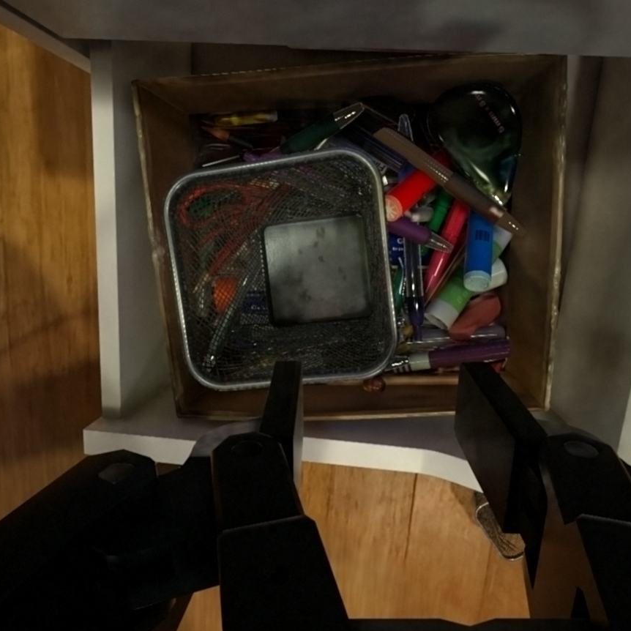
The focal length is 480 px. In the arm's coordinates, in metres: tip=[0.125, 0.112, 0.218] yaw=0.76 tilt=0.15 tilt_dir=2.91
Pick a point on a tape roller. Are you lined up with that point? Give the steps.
Tape roller: pixel (479, 151)
Spot straight below the gripper: (371, 293)
Offset right in the picture ≈ 0.064 m
Offset up in the picture ≈ 0.086 m
Picture right, in the arm's axes = (cos(yaw), sin(yaw)) = (cos(0.76), sin(0.76)) = (0.725, 0.689)
Picture up, in the arm's axes = (-sin(yaw), cos(yaw)) = (-0.689, 0.725)
Move = offset right · picture right + offset up · picture up = 0.064 · (0.725, 0.689) + 0.086 · (-0.689, 0.725) = (-0.013, 0.106) m
Goal = tip + move = (0.125, 0.112) + (-0.013, 0.106) = (0.112, 0.218) m
Distance to move = √((-0.013)² + 0.106²) = 0.107 m
Lined up (within 0.02 m)? 0.107 ≥ 0.02, so no
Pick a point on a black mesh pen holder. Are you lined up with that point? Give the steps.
Black mesh pen holder: pixel (318, 255)
Spot straight below the gripper: (371, 293)
Offset right in the picture ≈ -0.035 m
Offset up in the picture ≈ 0.023 m
Picture right, in the arm's axes = (cos(yaw), sin(yaw)) = (cos(0.76), sin(0.76)) = (0.725, 0.689)
Picture up, in the arm's axes = (-sin(yaw), cos(yaw)) = (-0.689, 0.725)
Move = offset right · picture right + offset up · picture up = -0.035 · (0.725, 0.689) + 0.023 · (-0.689, 0.725) = (-0.041, -0.007) m
Goal = tip + move = (0.125, 0.112) + (-0.041, -0.007) = (0.084, 0.105) m
Distance to move = √((-0.041)² + (-0.007)²) = 0.042 m
Lined up (within 0.02 m)? 0.042 ≥ 0.02, so no
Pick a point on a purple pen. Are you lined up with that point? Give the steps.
Purple pen: pixel (430, 241)
Spot straight below the gripper: (371, 293)
Offset right in the picture ≈ 0.037 m
Offset up in the picture ≈ 0.033 m
Picture right, in the arm's axes = (cos(yaw), sin(yaw)) = (cos(0.76), sin(0.76)) = (0.725, 0.689)
Picture up, in the arm's axes = (-sin(yaw), cos(yaw)) = (-0.689, 0.725)
Move = offset right · picture right + offset up · picture up = 0.037 · (0.725, 0.689) + 0.033 · (-0.689, 0.725) = (0.004, 0.049) m
Goal = tip + move = (0.125, 0.112) + (0.004, 0.049) = (0.129, 0.161) m
Distance to move = √(0.004² + 0.049²) = 0.049 m
Lined up (within 0.02 m)? 0.049 ≥ 0.02, so no
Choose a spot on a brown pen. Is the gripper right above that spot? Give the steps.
Brown pen: pixel (442, 173)
Spot straight below the gripper: (371, 293)
Offset right in the picture ≈ 0.042 m
Offset up in the picture ≈ 0.073 m
Picture right, in the arm's axes = (cos(yaw), sin(yaw)) = (cos(0.76), sin(0.76)) = (0.725, 0.689)
Picture up, in the arm's axes = (-sin(yaw), cos(yaw)) = (-0.689, 0.725)
Move = offset right · picture right + offset up · picture up = 0.042 · (0.725, 0.689) + 0.073 · (-0.689, 0.725) = (-0.020, 0.082) m
Goal = tip + move = (0.125, 0.112) + (-0.020, 0.082) = (0.105, 0.194) m
Distance to move = √((-0.020)² + 0.082²) = 0.084 m
Lined up (within 0.02 m)? 0.084 ≥ 0.02, so no
